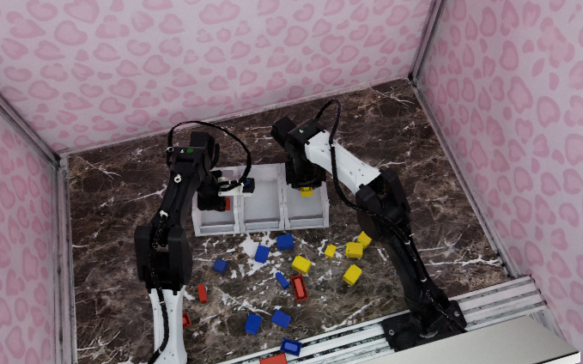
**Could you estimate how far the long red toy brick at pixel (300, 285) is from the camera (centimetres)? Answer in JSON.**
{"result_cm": 115.0}

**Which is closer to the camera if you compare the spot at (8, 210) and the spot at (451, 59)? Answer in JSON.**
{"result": "spot at (8, 210)"}

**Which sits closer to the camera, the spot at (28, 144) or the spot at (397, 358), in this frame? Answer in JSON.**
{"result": "spot at (397, 358)"}

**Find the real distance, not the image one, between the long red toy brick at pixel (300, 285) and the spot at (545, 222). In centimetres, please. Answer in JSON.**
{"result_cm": 61.4}

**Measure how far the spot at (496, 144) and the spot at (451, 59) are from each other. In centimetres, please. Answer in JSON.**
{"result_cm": 29.2}

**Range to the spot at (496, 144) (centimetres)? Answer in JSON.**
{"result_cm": 120.4}

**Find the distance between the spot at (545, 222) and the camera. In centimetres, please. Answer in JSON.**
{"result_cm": 108.3}

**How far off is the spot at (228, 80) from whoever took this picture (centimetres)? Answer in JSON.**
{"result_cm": 133.9}

